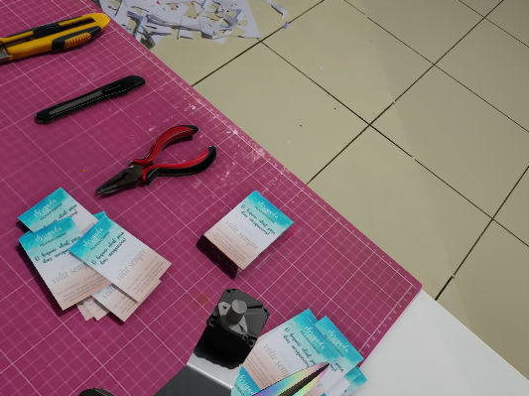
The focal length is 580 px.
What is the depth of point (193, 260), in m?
0.549
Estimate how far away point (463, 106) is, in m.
2.000
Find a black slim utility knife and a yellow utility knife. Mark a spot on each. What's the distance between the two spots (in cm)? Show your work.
Black slim utility knife: at (127, 86), depth ≈ 64.4 cm
Yellow utility knife: at (33, 45), depth ≈ 63.4 cm
Offset across the image ≈ 11.1 cm
Depth offset = 64.4 − 63.4 = 1.0 cm
Total distance = √(offset across the image² + depth offset²) = √(11.1² + 1.0²) = 11.1 cm
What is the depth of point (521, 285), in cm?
161.7
